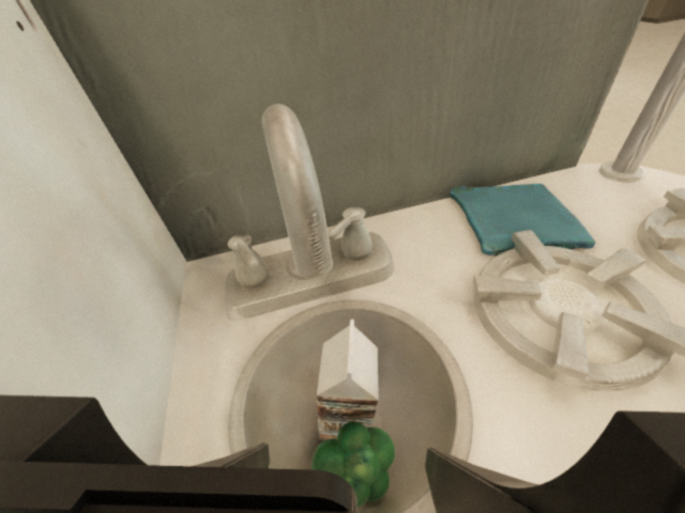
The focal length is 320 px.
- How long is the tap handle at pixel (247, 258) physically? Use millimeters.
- The longest side of the tap handle at pixel (247, 258) is approximately 48mm.
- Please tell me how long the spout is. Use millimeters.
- Based on the photo, the length of the spout is estimated at 90mm.
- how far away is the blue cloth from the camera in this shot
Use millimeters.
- From where the picture was taken, the blue cloth is about 337mm away.
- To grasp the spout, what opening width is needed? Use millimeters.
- A gripper closing on the spout needs an opening of about 19mm.
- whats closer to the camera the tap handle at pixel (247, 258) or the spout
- Depth-wise, of the tap handle at pixel (247, 258) and the spout, the nearer is the spout.
